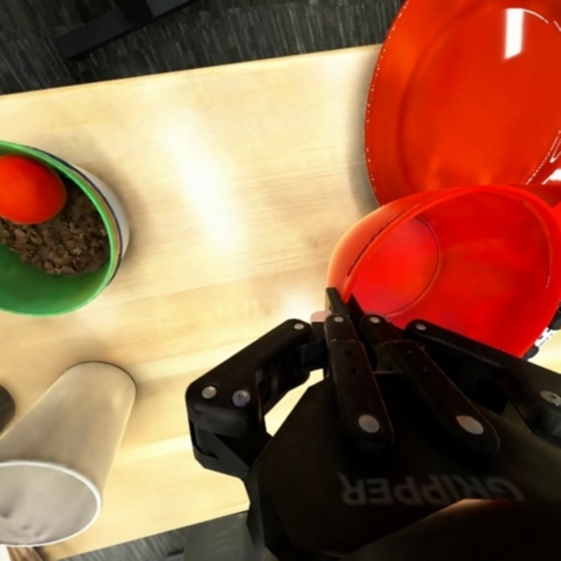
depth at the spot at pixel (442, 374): 0.081 metres
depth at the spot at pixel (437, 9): 0.205 metres
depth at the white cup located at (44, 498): 0.245 metres
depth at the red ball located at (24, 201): 0.172 metres
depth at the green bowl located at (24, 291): 0.214 metres
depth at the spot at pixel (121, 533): 0.414 metres
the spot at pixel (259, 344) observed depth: 0.102 metres
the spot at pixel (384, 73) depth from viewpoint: 0.211 metres
